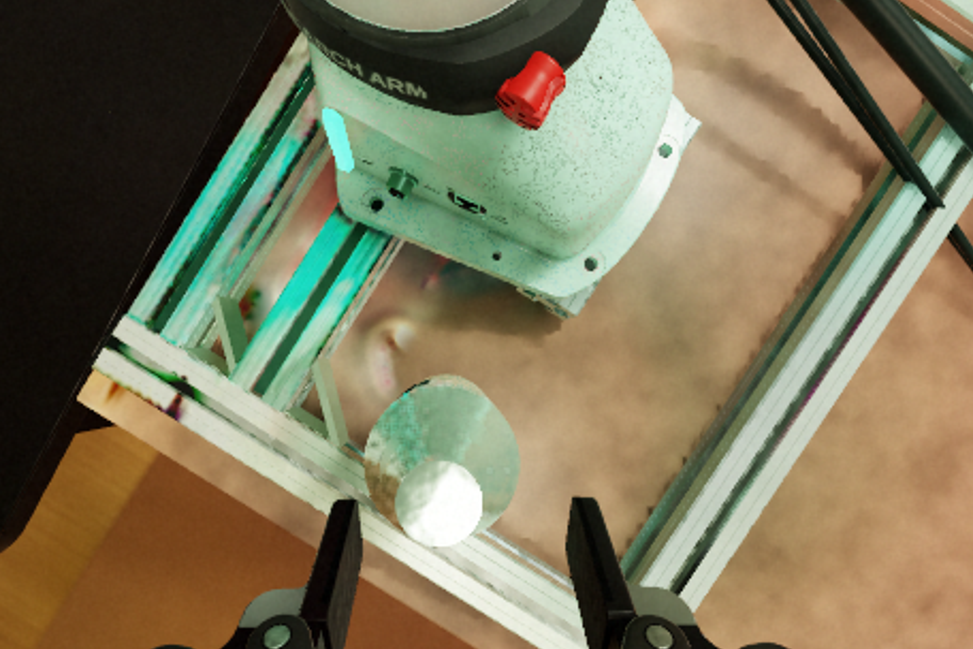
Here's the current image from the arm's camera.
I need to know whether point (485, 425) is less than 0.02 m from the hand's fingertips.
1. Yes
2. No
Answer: 2. No
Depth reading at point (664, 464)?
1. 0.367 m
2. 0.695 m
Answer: 1. 0.367 m
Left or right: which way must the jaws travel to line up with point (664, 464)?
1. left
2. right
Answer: 2. right
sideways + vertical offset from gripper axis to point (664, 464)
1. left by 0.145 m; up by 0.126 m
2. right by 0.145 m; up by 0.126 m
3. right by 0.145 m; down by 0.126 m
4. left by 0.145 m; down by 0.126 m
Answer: 3. right by 0.145 m; down by 0.126 m
